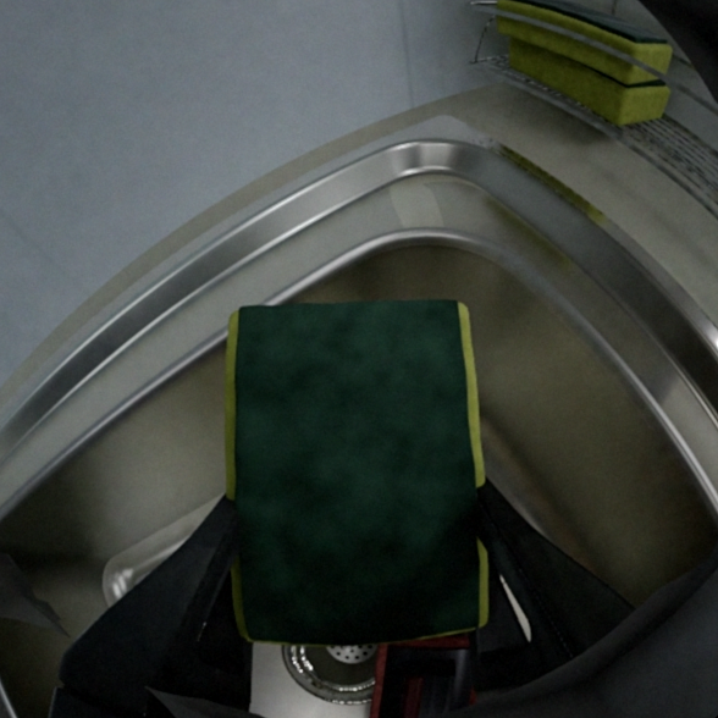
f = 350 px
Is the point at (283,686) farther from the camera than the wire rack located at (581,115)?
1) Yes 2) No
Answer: 1) Yes
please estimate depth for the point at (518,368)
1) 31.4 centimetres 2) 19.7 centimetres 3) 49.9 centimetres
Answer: 2) 19.7 centimetres
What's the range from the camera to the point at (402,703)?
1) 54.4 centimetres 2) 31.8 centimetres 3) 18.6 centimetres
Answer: 3) 18.6 centimetres
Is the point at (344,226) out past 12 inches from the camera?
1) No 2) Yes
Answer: 1) No
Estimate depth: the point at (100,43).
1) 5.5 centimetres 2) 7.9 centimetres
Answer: 2) 7.9 centimetres
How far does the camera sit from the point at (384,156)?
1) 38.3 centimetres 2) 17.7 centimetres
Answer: 2) 17.7 centimetres
